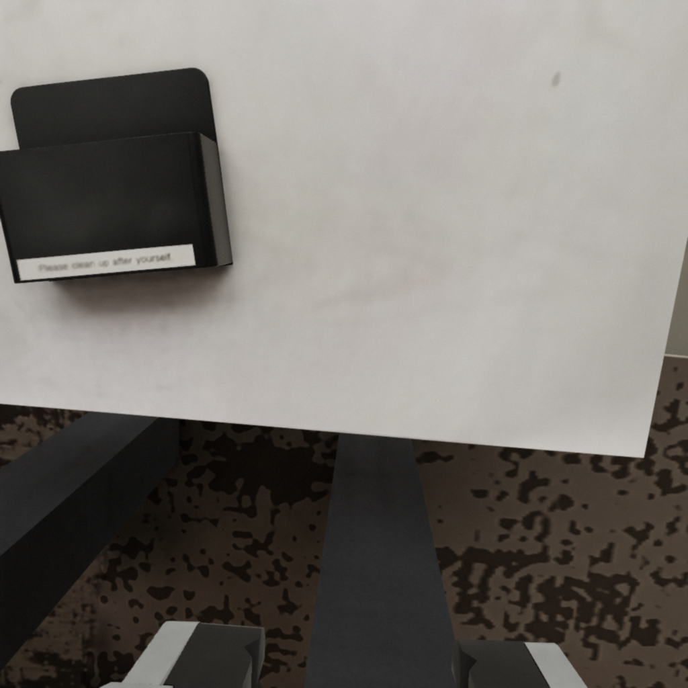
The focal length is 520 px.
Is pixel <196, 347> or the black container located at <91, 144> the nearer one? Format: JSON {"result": "black container located at <91, 144>"}
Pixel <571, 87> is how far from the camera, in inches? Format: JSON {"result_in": 12.1}
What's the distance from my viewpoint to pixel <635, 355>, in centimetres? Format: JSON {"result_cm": 33.8}
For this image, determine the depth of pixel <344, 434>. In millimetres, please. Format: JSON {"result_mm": 1017}
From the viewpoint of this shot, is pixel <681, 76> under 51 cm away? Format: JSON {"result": true}
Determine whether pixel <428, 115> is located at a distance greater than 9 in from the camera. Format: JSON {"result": true}
